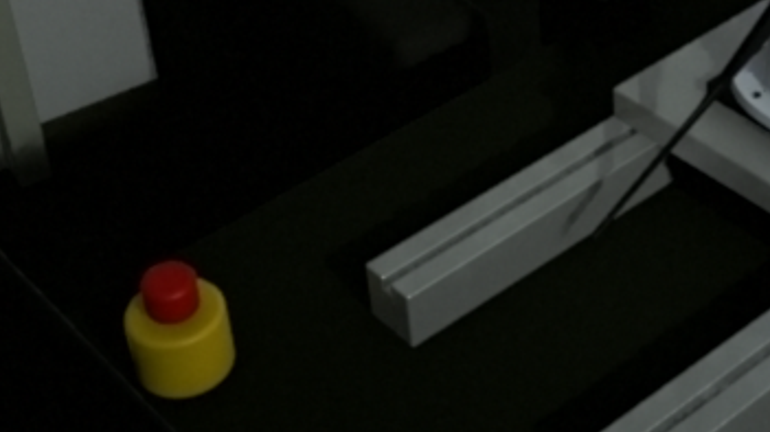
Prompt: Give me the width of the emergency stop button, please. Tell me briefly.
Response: Just about 0.07 metres.

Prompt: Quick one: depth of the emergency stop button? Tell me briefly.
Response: Estimated at 1.20 metres.

